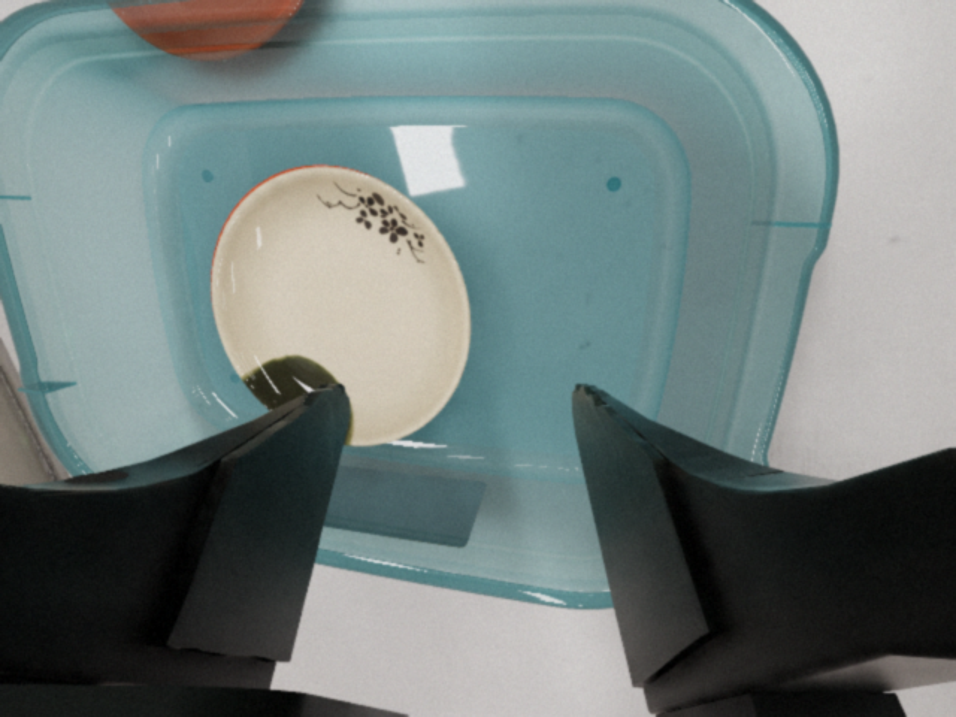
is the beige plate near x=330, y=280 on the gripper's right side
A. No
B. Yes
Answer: A
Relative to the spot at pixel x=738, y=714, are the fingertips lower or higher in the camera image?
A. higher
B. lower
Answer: A
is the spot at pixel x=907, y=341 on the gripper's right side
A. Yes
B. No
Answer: A
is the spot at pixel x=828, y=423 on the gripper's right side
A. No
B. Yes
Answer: B
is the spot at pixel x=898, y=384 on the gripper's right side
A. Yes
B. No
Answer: A
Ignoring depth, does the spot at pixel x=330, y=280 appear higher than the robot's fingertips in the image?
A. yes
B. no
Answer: A
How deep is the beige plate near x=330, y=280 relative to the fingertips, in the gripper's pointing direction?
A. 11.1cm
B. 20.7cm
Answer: A
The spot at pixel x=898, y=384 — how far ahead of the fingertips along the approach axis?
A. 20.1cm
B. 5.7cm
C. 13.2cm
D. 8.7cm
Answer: B
